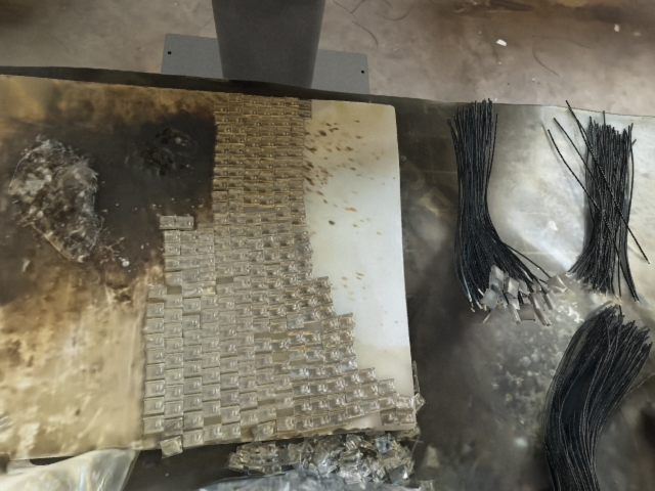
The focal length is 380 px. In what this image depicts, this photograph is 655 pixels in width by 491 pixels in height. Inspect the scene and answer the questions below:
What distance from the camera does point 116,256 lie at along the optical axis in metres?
0.362

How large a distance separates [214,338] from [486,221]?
0.330 meters

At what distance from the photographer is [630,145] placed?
532 millimetres

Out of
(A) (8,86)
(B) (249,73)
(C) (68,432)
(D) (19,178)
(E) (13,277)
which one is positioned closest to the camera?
(C) (68,432)

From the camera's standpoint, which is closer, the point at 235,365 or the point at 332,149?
the point at 235,365

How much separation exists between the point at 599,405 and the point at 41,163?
625 millimetres

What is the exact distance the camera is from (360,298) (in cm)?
38.7

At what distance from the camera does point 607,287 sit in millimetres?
458

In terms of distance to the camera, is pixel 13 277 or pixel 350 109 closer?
pixel 13 277

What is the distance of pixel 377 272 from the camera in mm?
398

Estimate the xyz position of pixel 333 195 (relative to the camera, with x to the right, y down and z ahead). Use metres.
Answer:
(0.006, -0.055, 0.417)

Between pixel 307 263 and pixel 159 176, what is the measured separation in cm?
17.9

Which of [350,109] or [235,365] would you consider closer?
[235,365]

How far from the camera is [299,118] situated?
0.435m

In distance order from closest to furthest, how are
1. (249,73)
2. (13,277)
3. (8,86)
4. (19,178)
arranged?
1. (13,277)
2. (19,178)
3. (8,86)
4. (249,73)

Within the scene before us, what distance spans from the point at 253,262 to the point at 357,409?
0.172 metres

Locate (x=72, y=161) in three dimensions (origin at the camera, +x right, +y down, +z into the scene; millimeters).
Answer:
(-255, -84, 378)

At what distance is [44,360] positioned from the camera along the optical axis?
0.327 meters

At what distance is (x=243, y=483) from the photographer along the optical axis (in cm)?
33.8

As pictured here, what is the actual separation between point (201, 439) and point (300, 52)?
1.720ft

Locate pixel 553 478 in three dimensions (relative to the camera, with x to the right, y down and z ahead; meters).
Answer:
(0.225, 0.232, 0.377)

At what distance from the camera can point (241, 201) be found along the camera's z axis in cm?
39.4

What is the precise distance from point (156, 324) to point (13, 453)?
0.141 meters
